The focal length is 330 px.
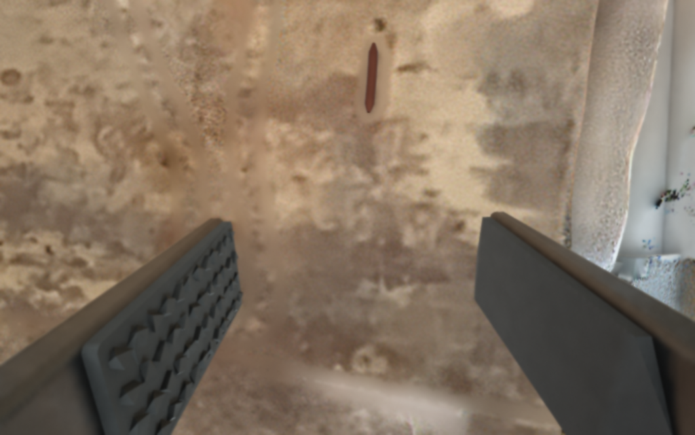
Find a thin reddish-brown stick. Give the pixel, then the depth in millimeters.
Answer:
(374, 64), 156 millimeters

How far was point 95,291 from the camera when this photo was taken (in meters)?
0.172

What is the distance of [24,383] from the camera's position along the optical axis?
1.36 inches

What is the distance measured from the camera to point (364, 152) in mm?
160

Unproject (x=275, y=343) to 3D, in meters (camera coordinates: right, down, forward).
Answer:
(-0.035, 0.061, 0.162)

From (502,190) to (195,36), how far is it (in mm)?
170

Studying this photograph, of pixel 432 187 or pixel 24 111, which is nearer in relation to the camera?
pixel 432 187

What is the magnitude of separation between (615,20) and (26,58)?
320mm

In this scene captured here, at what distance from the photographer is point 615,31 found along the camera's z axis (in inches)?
7.16

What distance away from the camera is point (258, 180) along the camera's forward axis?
16.5cm

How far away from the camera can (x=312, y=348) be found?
160 mm

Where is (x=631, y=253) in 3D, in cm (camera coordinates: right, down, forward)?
(19.6, 2.5, 23.1)

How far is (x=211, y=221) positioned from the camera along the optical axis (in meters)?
0.084

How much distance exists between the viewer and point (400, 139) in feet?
0.519

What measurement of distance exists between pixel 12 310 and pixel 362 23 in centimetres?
23.4

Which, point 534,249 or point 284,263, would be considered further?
point 284,263

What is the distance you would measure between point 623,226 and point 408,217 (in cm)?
12.8

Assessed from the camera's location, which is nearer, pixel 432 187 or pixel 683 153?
pixel 432 187
